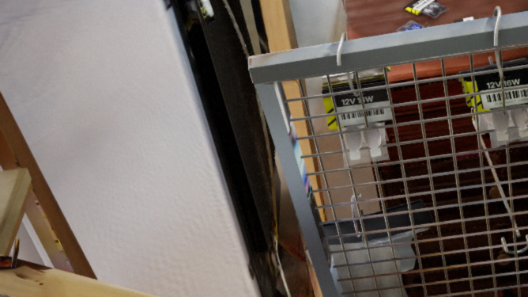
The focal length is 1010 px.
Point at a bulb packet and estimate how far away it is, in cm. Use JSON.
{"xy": [356, 147], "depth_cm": 91.0}
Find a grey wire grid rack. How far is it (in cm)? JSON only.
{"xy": [288, 154], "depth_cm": 90.9}
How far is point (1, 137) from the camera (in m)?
1.247
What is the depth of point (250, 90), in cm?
240.6
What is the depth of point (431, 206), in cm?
200.1
